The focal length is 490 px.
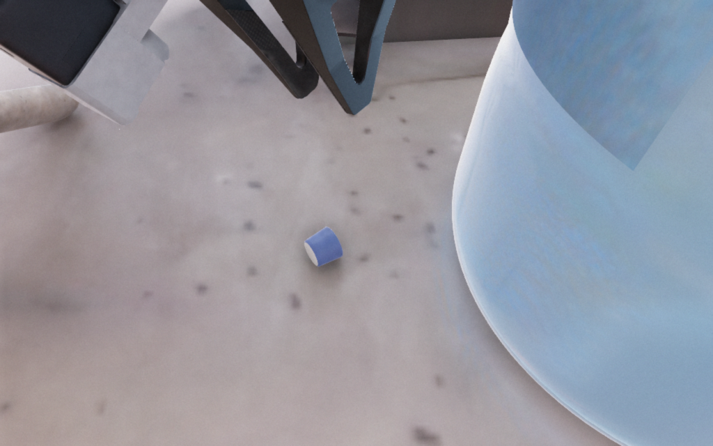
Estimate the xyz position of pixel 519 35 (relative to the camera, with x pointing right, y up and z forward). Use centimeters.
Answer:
(6.2, 7.1, 18.7)

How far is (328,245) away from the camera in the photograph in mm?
274

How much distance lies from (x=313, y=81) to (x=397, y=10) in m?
0.220

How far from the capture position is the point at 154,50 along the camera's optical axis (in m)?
0.155

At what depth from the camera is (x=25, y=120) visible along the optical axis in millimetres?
307

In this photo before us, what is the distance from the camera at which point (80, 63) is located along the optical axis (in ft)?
0.462

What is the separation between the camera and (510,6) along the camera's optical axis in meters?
0.451

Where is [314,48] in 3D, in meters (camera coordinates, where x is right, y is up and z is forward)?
(-0.016, 0.067, 0.188)

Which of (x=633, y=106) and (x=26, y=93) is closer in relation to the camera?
(x=633, y=106)

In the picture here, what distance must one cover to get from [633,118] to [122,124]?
15.4 cm

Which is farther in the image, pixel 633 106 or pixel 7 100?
pixel 7 100

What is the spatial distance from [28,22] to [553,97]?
0.515 feet

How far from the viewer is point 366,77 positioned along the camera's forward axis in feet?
0.730

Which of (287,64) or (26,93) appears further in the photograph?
(26,93)

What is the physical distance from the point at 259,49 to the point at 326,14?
5.7 cm

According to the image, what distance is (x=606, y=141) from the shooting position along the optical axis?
149 mm

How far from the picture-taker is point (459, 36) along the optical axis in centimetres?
46.4
